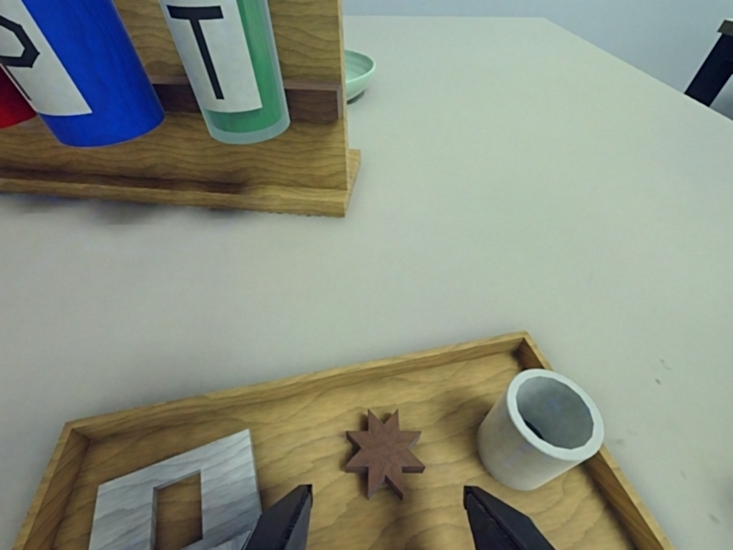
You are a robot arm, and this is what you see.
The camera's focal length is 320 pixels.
<question>Please report the distance between the lens and the cup at (528, 452).</question>
<answer>about 0.083m</answer>
<question>Estimate the camera's range to the star at (387, 462).</question>
<answer>about 0.100m</answer>
<question>is the point at (284, 199) behind the point at (447, 465) depth-wise</question>
<answer>yes</answer>
<question>Camera-to-purple-lidded green jar at (230, 84) range?</question>
<answer>about 0.124m</answer>
<question>camera to the point at (625, 468) distance pls</question>
<answer>about 0.110m</answer>
<question>Please give distance of the star at (387, 462) from the cup at (528, 452).</question>
<answer>about 0.041m</answer>
<question>Which one is less deep in the scene, the point at (204, 197) or the point at (77, 7)?</question>
<answer>the point at (77, 7)</answer>
